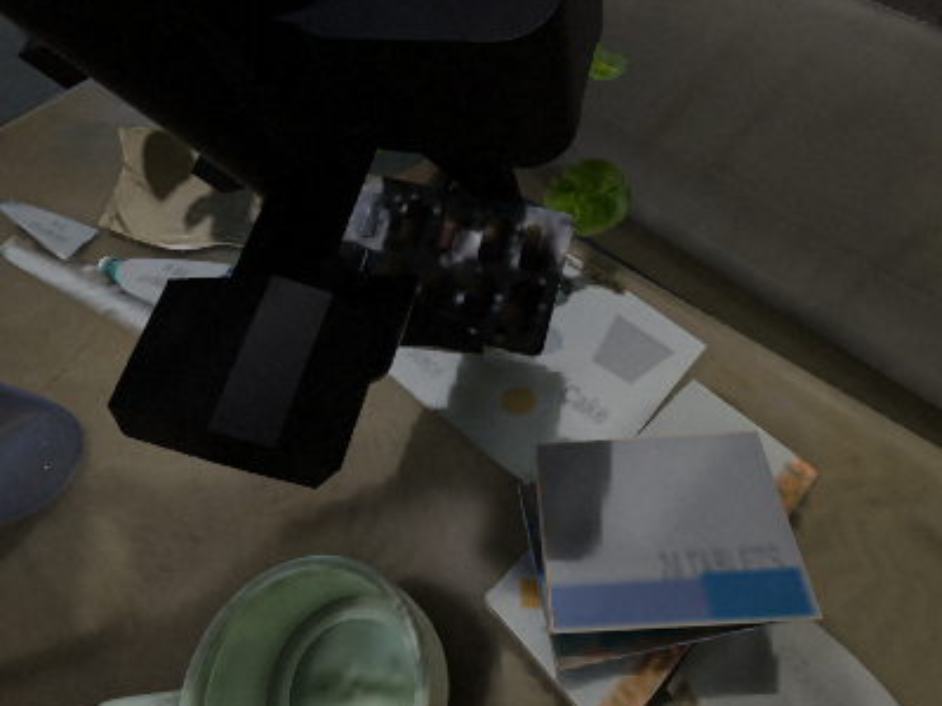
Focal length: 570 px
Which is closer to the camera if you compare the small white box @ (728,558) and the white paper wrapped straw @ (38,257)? the small white box
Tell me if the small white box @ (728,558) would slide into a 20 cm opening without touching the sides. yes
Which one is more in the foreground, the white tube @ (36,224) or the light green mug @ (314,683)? the light green mug
